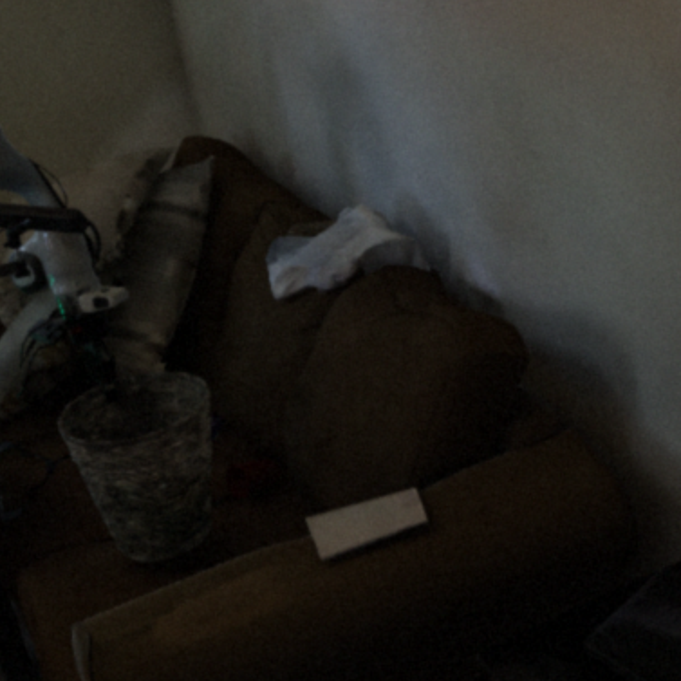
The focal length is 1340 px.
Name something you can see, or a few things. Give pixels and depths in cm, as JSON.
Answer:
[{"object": "white cloth", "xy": [293, 270], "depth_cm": 279.3}, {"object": "grey wicker basket", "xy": [149, 546], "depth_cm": 245.8}]

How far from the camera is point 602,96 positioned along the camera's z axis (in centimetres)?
205.0

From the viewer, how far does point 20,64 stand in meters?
3.923

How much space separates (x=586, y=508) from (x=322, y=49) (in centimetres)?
138.2

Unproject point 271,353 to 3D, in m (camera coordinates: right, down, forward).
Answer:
(-0.145, 0.027, 2.840)

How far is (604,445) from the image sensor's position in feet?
7.886

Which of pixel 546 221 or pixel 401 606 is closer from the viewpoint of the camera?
pixel 401 606

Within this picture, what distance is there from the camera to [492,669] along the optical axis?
5.896 ft

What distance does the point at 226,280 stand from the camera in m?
3.260

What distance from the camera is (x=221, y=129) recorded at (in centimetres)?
395.8

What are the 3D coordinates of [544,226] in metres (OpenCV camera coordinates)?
(0.357, -0.199, 2.348)

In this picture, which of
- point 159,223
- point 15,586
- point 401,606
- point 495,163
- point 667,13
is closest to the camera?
point 667,13

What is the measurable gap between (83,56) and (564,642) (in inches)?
107.02

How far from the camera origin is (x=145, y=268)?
332.3 cm

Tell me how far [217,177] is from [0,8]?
3.115 feet

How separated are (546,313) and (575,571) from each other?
1.771 feet

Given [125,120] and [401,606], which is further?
[125,120]

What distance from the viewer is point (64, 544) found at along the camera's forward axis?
2.714 m
